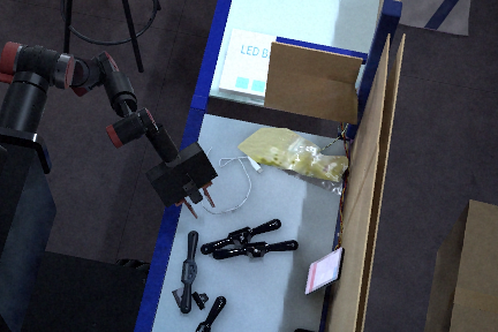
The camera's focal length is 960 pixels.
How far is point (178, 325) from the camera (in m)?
2.232
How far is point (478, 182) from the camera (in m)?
3.279
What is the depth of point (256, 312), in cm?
225.9
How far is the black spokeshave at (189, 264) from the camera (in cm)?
238.3
